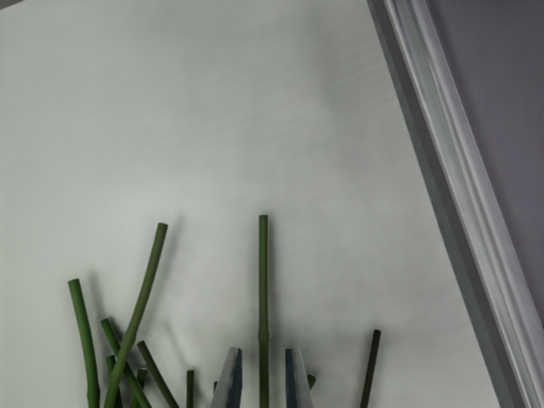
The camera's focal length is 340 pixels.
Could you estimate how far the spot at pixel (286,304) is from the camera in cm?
18.7 cm.
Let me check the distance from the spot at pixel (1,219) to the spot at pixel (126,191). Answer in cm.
7.1 cm.
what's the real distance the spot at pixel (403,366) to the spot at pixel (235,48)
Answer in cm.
19.9 cm.
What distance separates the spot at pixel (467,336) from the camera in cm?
18.8 cm.
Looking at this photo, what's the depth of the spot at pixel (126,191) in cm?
18.5 cm.
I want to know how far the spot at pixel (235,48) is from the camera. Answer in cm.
18.3 cm.
